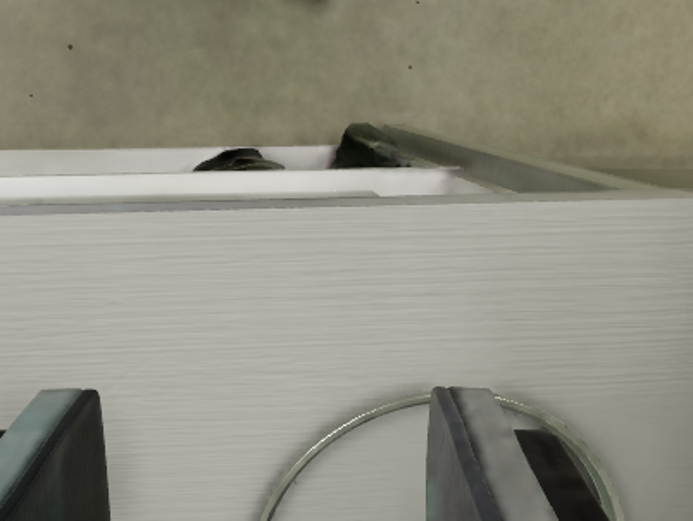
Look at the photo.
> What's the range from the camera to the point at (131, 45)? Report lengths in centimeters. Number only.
133.1
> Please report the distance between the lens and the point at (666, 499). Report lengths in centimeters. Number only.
55.2
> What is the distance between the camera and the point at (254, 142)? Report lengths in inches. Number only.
54.7
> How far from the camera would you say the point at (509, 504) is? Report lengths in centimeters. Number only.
7.3
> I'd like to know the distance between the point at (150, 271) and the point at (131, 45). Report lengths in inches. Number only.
37.5
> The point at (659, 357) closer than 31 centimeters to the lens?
no
